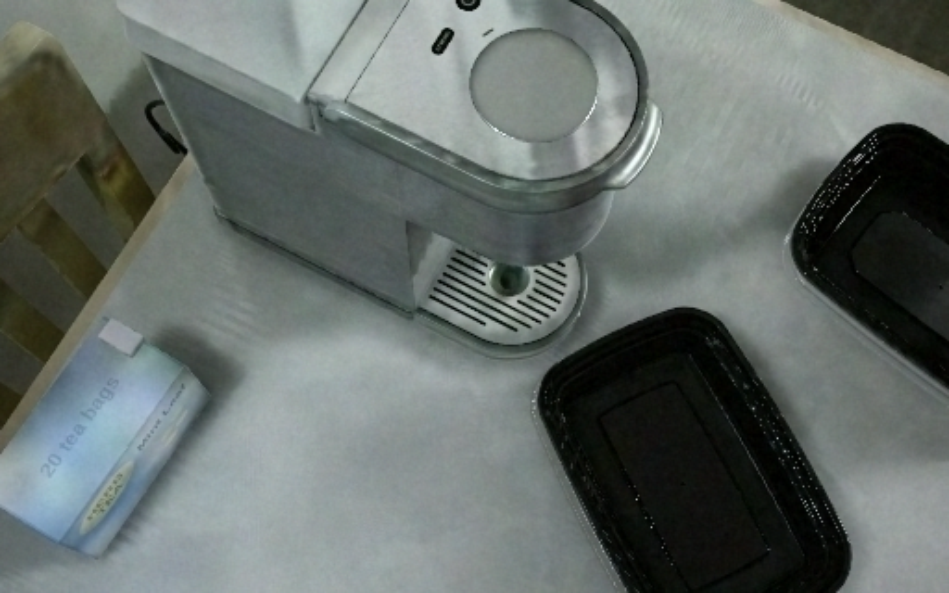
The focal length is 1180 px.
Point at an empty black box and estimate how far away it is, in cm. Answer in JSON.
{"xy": [642, 397], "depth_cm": 82.7}
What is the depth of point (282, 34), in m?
0.587
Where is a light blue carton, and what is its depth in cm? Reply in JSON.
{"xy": [132, 432], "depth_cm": 73.9}
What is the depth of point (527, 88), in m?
0.566
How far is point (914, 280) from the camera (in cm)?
85.7
